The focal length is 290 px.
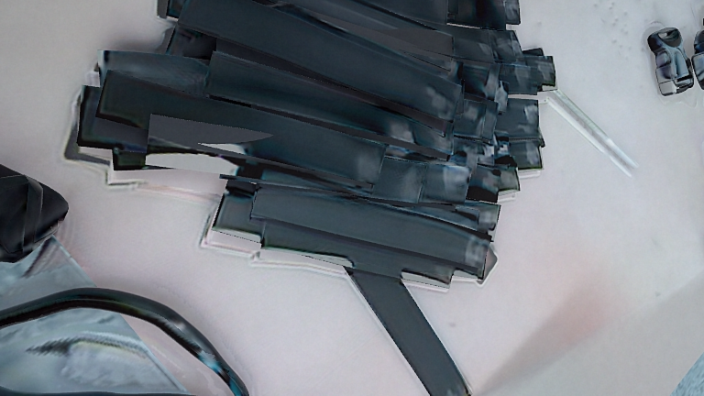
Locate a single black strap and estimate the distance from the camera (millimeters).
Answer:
(387, 301), 150 millimeters

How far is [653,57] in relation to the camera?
219 mm

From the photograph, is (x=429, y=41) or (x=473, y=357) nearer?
(x=429, y=41)

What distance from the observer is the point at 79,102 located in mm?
115

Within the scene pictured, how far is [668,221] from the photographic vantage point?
0.222 m

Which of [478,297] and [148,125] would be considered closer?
[148,125]

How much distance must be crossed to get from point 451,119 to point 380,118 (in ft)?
0.116

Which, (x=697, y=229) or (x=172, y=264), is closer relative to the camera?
(x=172, y=264)

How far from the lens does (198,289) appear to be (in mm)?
126

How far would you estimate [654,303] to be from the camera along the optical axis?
216 millimetres

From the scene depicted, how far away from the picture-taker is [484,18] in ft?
0.541

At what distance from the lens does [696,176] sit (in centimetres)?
23.3

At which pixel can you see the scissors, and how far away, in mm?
(54,303), 103 mm

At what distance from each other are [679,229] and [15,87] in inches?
15.73

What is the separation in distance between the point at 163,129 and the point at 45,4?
6.6 cm

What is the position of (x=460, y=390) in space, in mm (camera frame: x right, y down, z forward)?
(60, 107, 163)

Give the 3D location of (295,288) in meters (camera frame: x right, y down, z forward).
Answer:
(-0.027, 0.043, 0.139)

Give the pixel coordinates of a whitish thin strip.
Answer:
(593, 126)

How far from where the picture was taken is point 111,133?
0.113 m

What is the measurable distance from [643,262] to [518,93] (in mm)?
163
